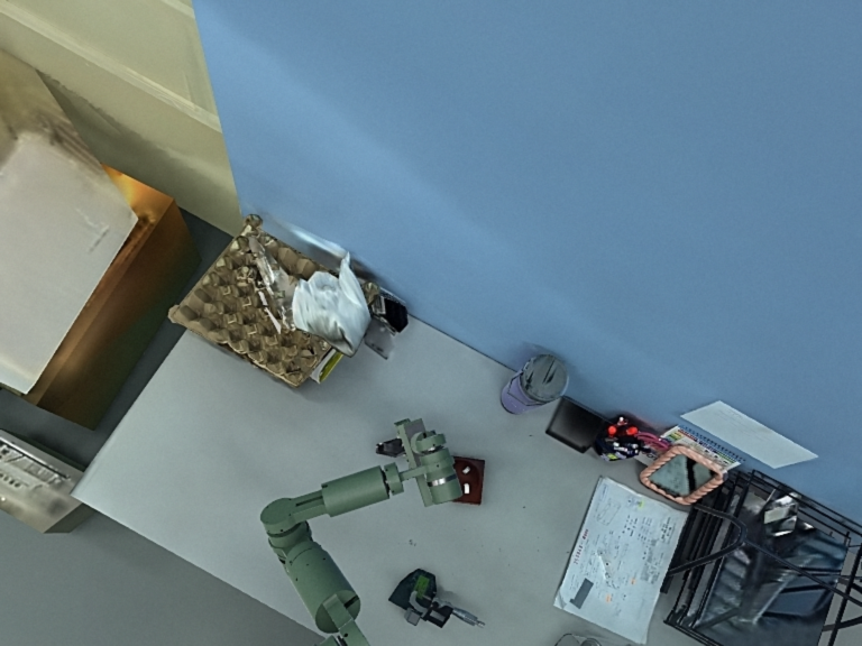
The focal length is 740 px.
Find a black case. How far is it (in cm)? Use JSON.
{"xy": [393, 315], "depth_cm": 174.8}
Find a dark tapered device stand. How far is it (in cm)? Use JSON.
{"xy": [411, 598], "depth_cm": 154.4}
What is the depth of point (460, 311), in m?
1.62
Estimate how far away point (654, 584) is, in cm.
170.7
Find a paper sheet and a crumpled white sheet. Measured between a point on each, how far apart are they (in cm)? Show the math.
Paper sheet: at (624, 579), depth ~ 170.1 cm
Crumpled white sheet: at (338, 321), depth ~ 157.8 cm
Gap in the image plane ~ 87.1 cm
Depth gap = 170.1 - 157.8 = 12.3 cm
Total distance = sqrt(gap in the image plane**2 + depth gap**2) = sqrt(87.1**2 + 12.3**2) = 88.0 cm
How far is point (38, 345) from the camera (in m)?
1.81
